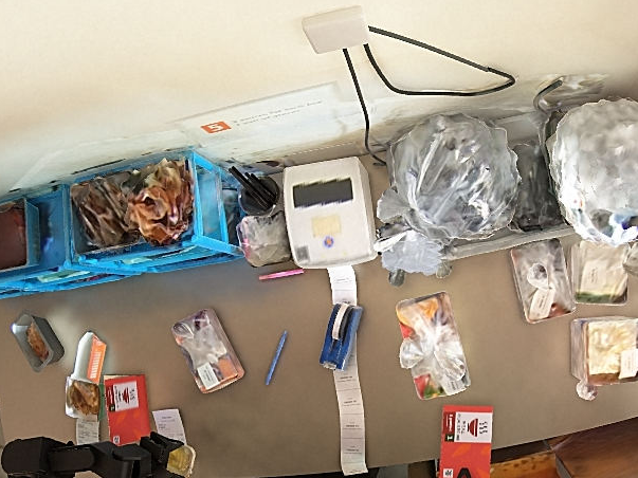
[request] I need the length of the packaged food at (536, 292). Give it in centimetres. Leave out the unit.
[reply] 17.2
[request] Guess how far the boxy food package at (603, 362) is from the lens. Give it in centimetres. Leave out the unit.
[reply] 102.7
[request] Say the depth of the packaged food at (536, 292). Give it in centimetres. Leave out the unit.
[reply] 113.9
